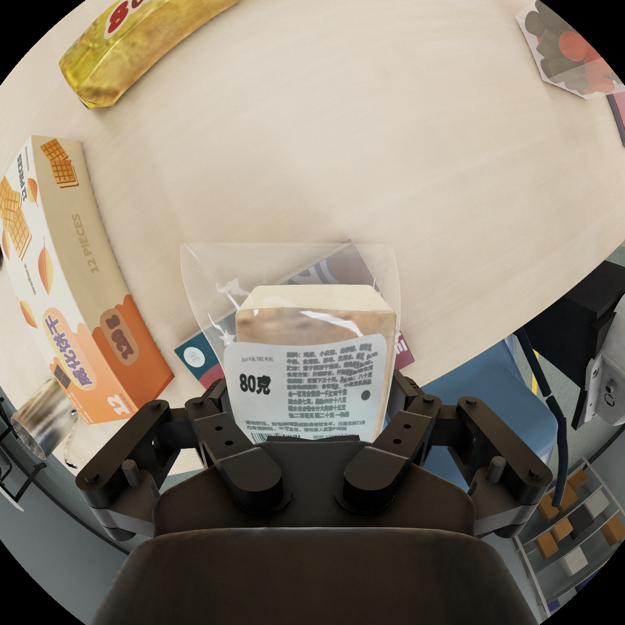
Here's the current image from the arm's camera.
[request] Tell me how far it is between the spot at (45, 364) and the silver metal pitcher at (46, 418).
[reply] 7.2 cm
[request] I need to know which of the silver metal pitcher at (46, 418) and the gold snack packet at (128, 75) is farther from the camera.
[reply] the silver metal pitcher
[request] Who's closer to the camera, the spot at (45, 364) or the spot at (293, 240)?
[reply] the spot at (293, 240)
[request] Estimate how far from the lens the spot at (409, 124) is.
[reply] 13.5 cm
